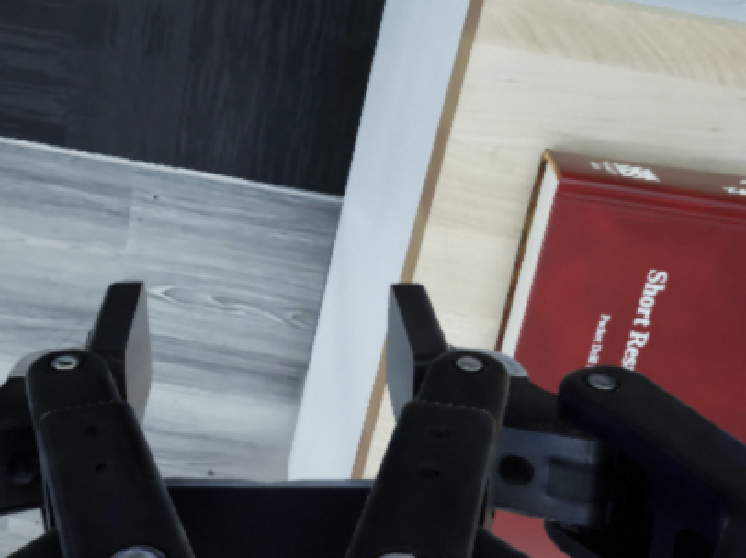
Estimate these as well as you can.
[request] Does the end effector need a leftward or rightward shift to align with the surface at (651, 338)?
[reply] Right
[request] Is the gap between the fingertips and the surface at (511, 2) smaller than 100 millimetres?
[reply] No
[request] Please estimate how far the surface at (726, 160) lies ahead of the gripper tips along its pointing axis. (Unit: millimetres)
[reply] ~233 millimetres
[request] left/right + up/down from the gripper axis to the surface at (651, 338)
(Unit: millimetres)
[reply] Right: 169 millimetres; down: 94 millimetres
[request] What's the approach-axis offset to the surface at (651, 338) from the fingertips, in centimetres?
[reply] ~20.1 centimetres
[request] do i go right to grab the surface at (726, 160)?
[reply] Yes
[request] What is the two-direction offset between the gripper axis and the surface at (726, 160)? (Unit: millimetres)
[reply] Right: 205 millimetres; down: 22 millimetres
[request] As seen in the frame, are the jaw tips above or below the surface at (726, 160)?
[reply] Below
